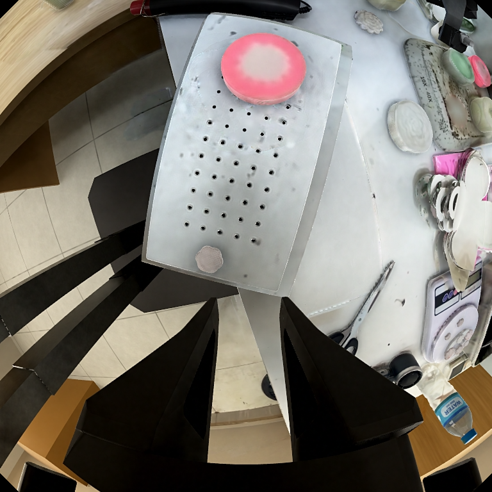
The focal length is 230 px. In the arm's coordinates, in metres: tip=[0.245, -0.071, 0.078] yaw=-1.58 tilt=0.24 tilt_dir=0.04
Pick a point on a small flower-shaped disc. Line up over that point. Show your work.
Small flower-shaped disc: at (208, 254)
Going straight down, the gripper lands at: (249, 279)
Gap right in the image ≈ -0.022 m
Gap up in the image ≈ 0.018 m
Image right, in the arm's axes = (cos(yaw), sin(yaw)) = (cos(-1.58), sin(-1.58)) = (-0.009, -1.000)
Image up, in the arm's axes = (-sin(yaw), cos(yaw)) = (1.000, -0.009)
Move = gap right · image right + gap up · image up = -0.022 · (-0.009, -1.000) + 0.018 · (1.000, -0.009) = (0.018, 0.022) m
Target = tip + move = (0.245, -0.071) + (0.018, 0.022) = (0.263, -0.049) m
Distance to move = √(0.018² + 0.022²) = 0.028 m
Already lined up (within 0.02 m)? 0.028 ≥ 0.02, so no
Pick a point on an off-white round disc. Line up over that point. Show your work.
Off-white round disc: at (405, 125)
Going straight down, the gripper lands at: (249, 279)
Gap right in the image ≈ 0.201 m
Gap up in the image ≈ 0.144 m
Image right, in the arm's axes = (cos(yaw), sin(yaw)) = (cos(-1.58), sin(-1.58)) = (-0.009, -1.000)
Image up, in the arm's axes = (-sin(yaw), cos(yaw)) = (1.000, -0.009)
Move = gap right · image right + gap up · image up = 0.201 · (-0.009, -1.000) + 0.144 · (1.000, -0.009) = (0.142, -0.202) m
Target = tip + move = (0.245, -0.071) + (0.142, -0.202) = (0.387, -0.273) m
Distance to move = √(0.142² + (-0.202)²) = 0.247 m
Already lined up (within 0.02 m)? 0.247 ≥ 0.02, so no
